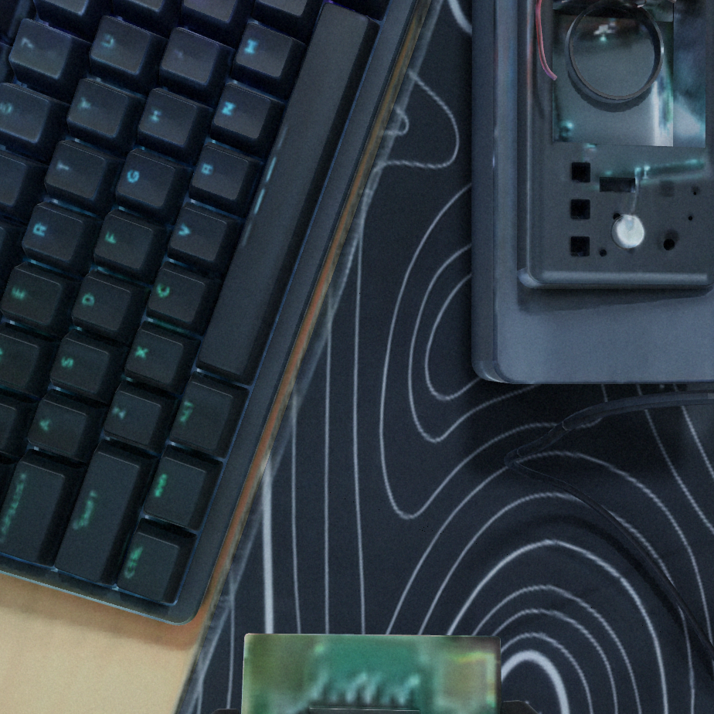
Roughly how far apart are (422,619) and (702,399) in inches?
6.54

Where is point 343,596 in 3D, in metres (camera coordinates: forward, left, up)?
(0.290, 0.004, -0.079)

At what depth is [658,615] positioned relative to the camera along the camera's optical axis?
0.292 metres

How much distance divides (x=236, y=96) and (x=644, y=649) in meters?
0.220

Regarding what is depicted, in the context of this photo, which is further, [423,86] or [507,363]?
[423,86]

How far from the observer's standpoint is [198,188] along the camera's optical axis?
262 millimetres

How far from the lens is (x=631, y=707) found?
29.2cm

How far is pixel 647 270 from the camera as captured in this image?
0.243m

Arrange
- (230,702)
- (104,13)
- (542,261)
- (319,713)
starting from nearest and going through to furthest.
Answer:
(319,713) → (542,261) → (104,13) → (230,702)

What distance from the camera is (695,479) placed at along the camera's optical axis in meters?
0.292

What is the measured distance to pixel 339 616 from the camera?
29.0 cm

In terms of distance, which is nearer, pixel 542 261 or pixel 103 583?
pixel 542 261

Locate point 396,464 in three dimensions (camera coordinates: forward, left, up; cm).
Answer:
(29.0, -1.3, -3.5)

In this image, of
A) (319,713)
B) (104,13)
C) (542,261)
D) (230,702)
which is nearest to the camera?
(319,713)

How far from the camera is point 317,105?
0.866ft

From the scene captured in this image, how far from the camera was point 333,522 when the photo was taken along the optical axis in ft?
0.952

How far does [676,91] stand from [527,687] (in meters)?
0.194

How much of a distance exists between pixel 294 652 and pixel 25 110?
19.5 centimetres

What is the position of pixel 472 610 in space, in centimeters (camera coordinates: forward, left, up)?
(29.1, -3.8, -8.4)

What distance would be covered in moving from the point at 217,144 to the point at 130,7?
45mm

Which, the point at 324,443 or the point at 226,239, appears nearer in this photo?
the point at 226,239

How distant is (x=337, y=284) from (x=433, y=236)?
0.116 ft

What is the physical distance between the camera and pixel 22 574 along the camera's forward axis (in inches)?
10.52
